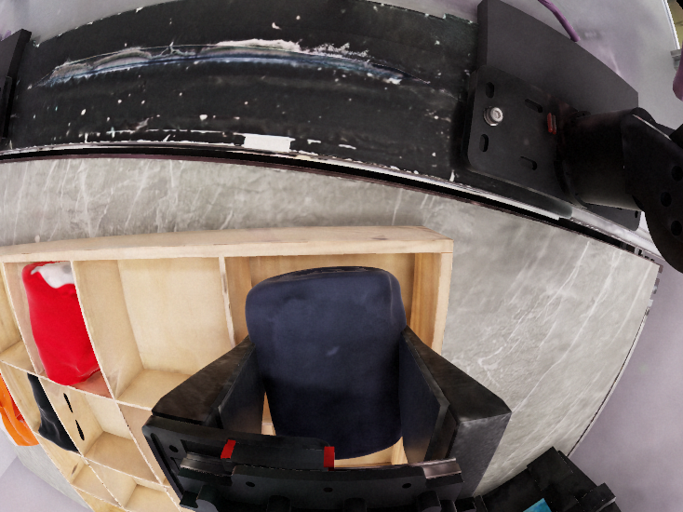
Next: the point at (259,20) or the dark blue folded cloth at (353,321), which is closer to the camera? The dark blue folded cloth at (353,321)
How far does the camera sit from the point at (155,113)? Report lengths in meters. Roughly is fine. 0.16 m
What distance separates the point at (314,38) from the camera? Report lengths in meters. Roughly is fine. 0.15 m
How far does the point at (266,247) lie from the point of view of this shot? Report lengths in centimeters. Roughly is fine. 13 cm
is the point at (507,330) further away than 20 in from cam No
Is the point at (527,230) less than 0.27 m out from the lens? Yes
